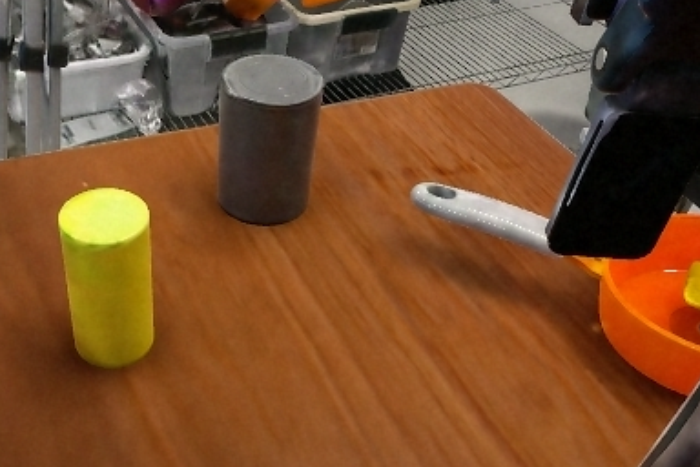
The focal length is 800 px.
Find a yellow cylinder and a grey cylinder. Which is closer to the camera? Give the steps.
Yellow cylinder: pixel (117, 318), depth: about 27.5 cm
Grey cylinder: pixel (263, 172), depth: about 33.8 cm
Depths: 27.5 < 33.8
Answer: yellow cylinder
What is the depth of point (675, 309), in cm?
32.2
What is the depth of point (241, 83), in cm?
32.9
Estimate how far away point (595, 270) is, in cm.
30.6
